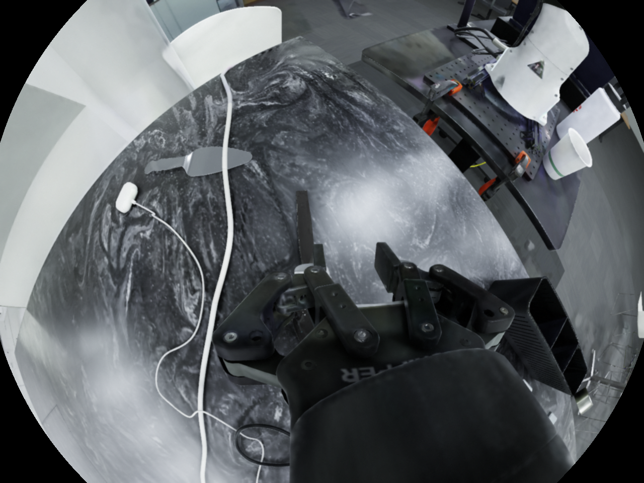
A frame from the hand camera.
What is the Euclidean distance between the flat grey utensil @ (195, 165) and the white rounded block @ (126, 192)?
Roughly 0.162 m

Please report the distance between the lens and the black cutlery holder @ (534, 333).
Roughly 0.197 m

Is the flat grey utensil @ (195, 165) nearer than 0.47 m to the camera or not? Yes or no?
Yes

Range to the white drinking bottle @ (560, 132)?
Roughly 0.337 m

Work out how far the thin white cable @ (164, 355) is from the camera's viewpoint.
Roughly 0.278 m

